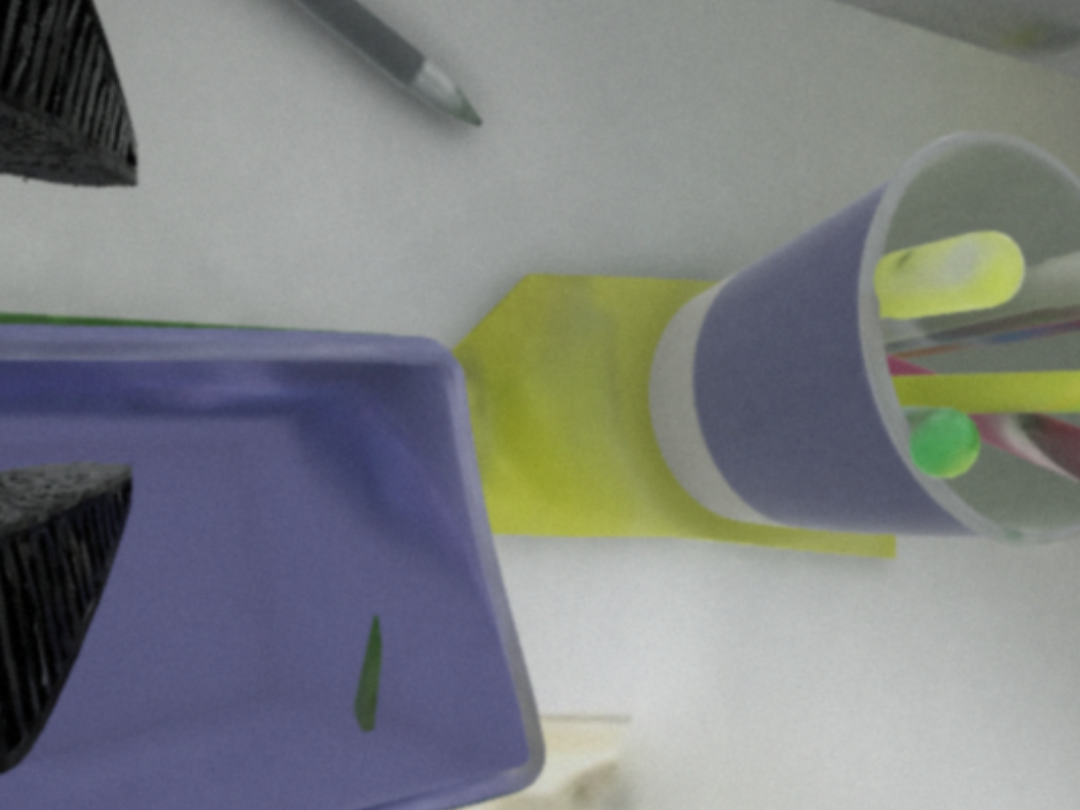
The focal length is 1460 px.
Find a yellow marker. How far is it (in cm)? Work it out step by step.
Position in the image: (910, 286)
Endpoints: (943, 241), (955, 311)
Size in the image = sqrt((955 - 943)^2 + (311 - 241)^2) = 71 px
Physical size: about 1.2 cm
Depth = focal length * physical size / size in the image = 1460 * 1.2 / 71 = 24.7 cm
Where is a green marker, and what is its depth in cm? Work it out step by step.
Position in the image: (959, 446)
Endpoints: (910, 442), (980, 442)
Size in the image = 980 - 910 = 70 px
Physical size: about 1.3 cm
Depth = focal length * physical size / size in the image = 1460 * 1.3 / 70 = 27.1 cm
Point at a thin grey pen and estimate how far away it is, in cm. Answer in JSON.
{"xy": [394, 57], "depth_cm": 33.9}
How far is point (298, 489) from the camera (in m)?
0.297
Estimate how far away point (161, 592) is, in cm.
29.9
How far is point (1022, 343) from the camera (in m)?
0.343
